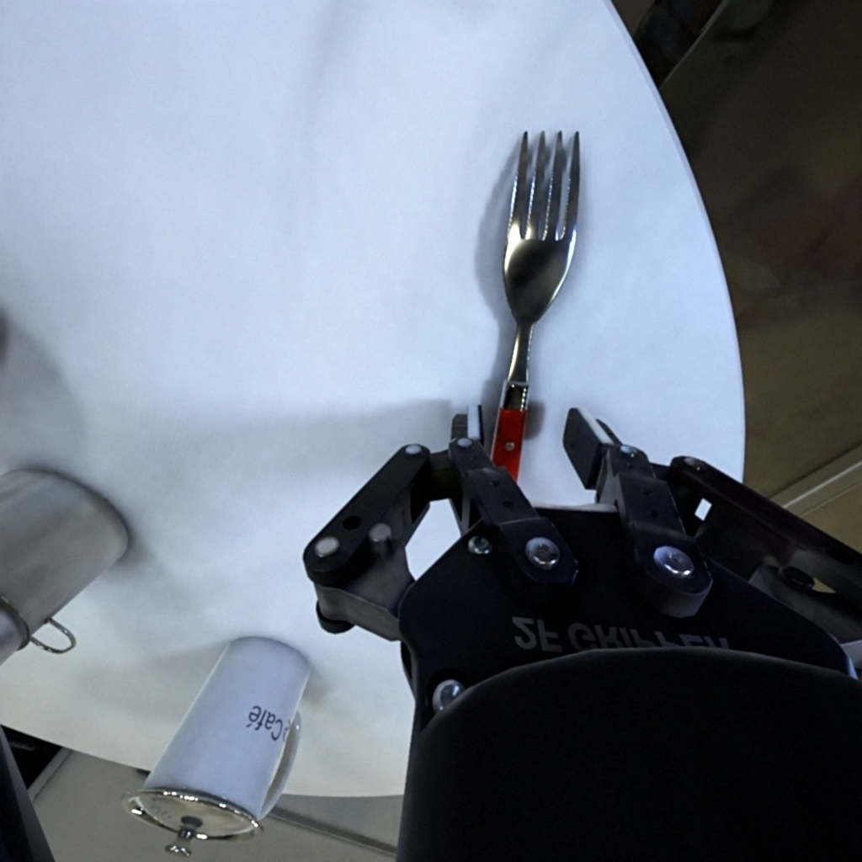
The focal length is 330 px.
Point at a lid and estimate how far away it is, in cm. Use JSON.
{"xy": [141, 806], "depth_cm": 22.8}
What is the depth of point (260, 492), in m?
0.22
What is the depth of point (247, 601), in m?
0.27
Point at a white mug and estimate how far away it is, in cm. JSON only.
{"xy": [260, 685], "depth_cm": 26.8}
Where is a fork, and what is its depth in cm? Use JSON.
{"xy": [545, 257], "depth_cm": 13.1}
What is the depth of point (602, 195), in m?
0.13
